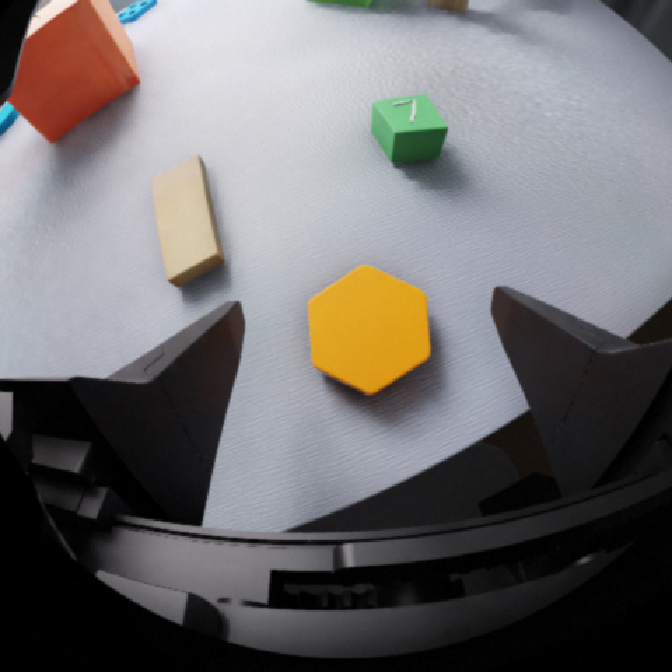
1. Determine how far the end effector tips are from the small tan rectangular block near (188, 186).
I estimate 11.7 cm.
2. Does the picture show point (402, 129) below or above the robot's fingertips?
Point (402, 129) appears above the robot's fingertips in the picture.
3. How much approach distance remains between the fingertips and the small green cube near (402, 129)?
6.9 cm more.
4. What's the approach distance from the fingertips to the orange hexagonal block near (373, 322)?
About 1.3 cm along the axis.
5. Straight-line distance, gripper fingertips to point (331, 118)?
Distance is 13.0 cm.
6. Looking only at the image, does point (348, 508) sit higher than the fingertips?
No.
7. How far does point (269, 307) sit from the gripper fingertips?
Roughly 5.6 cm.
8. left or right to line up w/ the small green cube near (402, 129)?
Easy: right.
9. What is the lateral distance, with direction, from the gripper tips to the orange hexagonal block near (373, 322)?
About 0.3 cm to the right.
